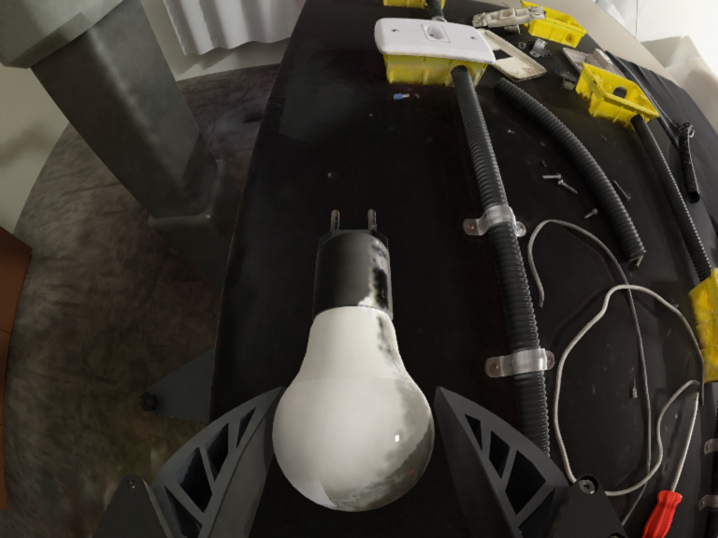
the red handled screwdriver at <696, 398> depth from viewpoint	15.2 centimetres
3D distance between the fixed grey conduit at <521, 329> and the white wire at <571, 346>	4.7 centimetres
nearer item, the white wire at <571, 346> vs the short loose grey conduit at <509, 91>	the white wire
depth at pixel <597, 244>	22.0 centimetres
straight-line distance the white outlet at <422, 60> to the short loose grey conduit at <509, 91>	9.6 centimetres
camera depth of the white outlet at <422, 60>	26.2 centimetres
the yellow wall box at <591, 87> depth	27.9 centimetres
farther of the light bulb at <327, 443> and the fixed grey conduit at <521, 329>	the fixed grey conduit
